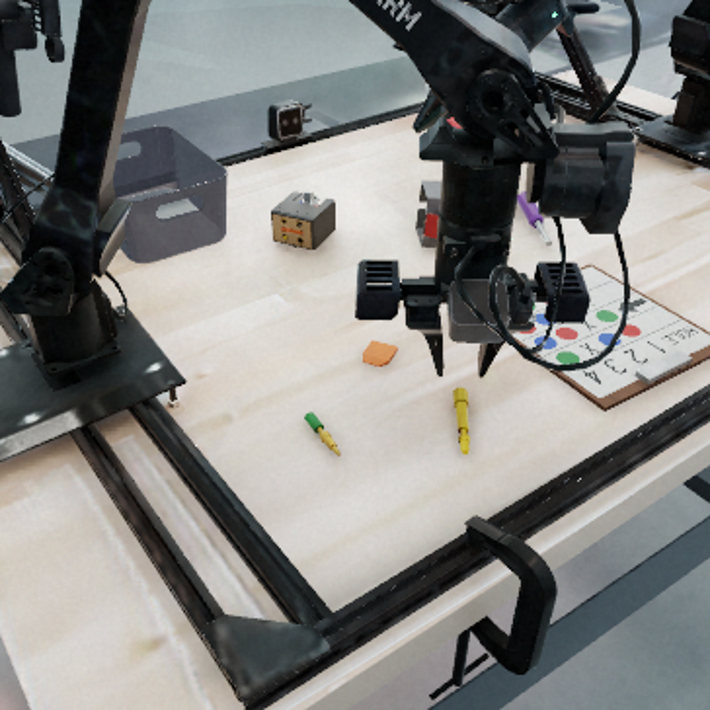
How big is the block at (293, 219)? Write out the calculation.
True size ≈ 7.6 cm
Endpoints: (271, 219), (335, 219)
Size in pixels = 335 - 271 = 64 px
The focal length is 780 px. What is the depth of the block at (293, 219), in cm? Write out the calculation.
Depth = focal length × true size / size in pixels = 780 × 7.6 / 64 = 92.6 cm
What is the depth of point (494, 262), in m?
0.59
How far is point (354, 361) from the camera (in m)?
0.75
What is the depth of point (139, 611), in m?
0.54
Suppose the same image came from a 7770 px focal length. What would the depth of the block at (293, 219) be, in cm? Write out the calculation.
Depth = focal length × true size / size in pixels = 7770 × 7.6 / 64 = 922.7 cm
